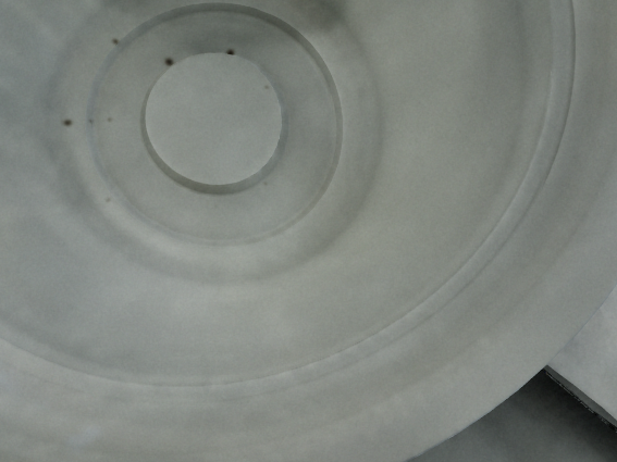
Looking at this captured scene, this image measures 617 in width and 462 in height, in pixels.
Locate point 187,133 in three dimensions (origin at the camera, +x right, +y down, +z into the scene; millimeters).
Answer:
(-38, -29, 96)

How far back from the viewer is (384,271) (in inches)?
2.98

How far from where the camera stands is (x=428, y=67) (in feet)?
0.316

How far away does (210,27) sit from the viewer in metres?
0.108

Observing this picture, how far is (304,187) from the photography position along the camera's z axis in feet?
0.341

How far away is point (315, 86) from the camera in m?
0.112

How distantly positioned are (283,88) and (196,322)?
0.077 meters

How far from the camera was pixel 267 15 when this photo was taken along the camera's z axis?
112 mm

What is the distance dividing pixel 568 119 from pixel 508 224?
2.1 cm

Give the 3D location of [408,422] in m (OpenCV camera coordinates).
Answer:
(0.011, 0.024, 0.044)

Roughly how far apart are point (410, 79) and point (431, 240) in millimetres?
48

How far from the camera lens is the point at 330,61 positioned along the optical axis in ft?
0.368

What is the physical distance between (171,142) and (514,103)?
0.081m

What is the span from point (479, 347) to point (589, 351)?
0.209 feet

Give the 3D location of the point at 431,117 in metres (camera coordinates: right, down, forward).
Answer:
(0.026, -0.027, 0.094)

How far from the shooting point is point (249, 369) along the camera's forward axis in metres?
0.058

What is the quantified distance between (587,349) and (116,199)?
12.5cm

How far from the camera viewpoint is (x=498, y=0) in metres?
0.085
